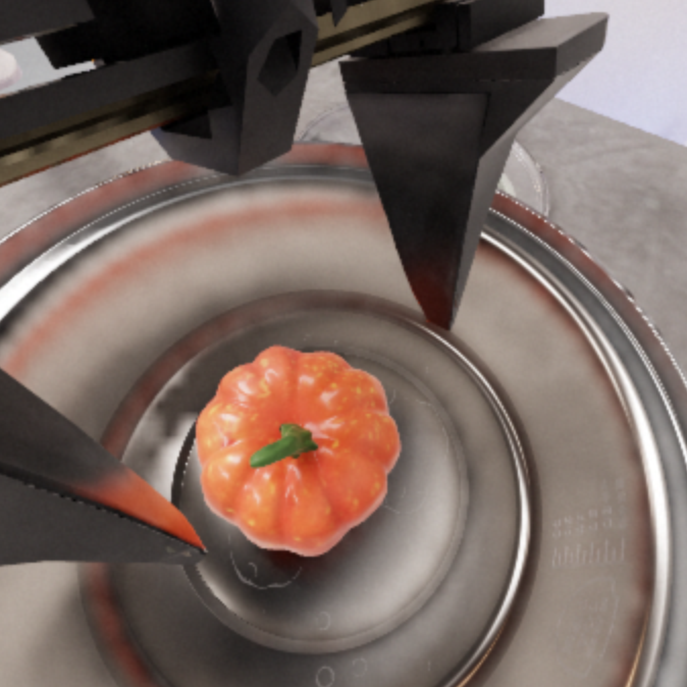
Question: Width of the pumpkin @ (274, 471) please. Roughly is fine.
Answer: 7 centimeters

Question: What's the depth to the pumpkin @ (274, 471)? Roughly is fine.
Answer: 14 centimeters

